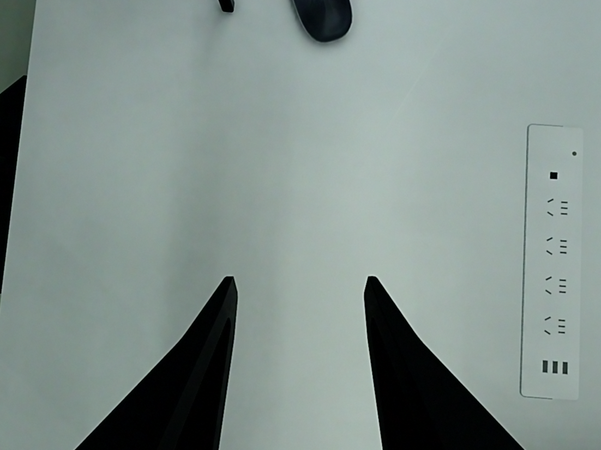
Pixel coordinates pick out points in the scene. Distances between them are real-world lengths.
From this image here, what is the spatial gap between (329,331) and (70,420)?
292 millimetres

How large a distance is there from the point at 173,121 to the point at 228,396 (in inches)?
12.10

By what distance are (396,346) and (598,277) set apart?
38.5 cm

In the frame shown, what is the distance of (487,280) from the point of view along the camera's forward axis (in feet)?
1.10

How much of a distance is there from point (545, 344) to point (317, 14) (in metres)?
0.43

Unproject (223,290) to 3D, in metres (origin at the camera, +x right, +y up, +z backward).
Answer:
(-0.027, -0.023, -0.111)

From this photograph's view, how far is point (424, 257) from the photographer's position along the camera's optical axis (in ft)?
1.10

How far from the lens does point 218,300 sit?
0.11 metres

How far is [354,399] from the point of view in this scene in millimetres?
335

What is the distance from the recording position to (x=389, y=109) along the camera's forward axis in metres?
0.34

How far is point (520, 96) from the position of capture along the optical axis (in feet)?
1.11

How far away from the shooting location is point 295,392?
336mm

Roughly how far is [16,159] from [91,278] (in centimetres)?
42.0

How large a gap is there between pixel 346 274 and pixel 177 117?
10.15 inches

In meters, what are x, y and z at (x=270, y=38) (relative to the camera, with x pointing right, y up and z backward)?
(-0.034, 0.214, -0.343)

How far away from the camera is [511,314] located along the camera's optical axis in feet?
1.10

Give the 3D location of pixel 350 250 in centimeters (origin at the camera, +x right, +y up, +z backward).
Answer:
(5.5, -2.7, -33.8)

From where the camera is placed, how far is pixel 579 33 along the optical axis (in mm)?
338
